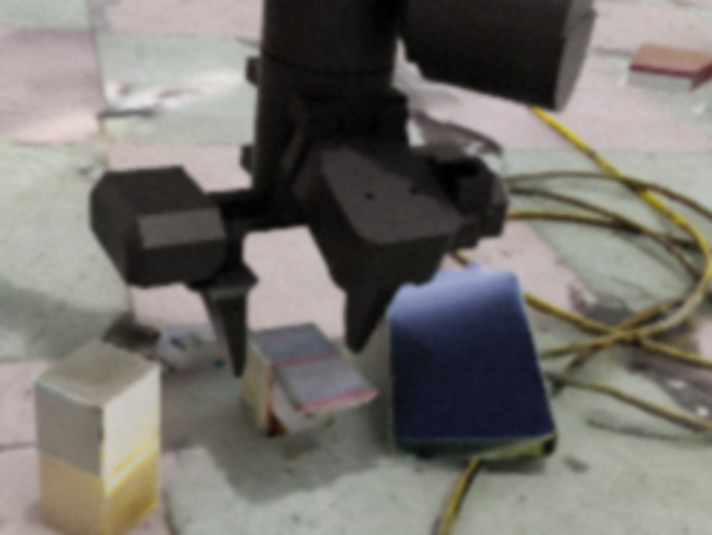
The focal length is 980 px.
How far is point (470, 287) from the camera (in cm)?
59.2
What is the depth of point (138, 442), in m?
0.401
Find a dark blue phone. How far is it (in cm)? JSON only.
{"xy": [461, 339], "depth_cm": 54.6}
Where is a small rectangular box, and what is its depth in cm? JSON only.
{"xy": [101, 401], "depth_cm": 37.1}
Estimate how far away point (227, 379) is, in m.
0.523
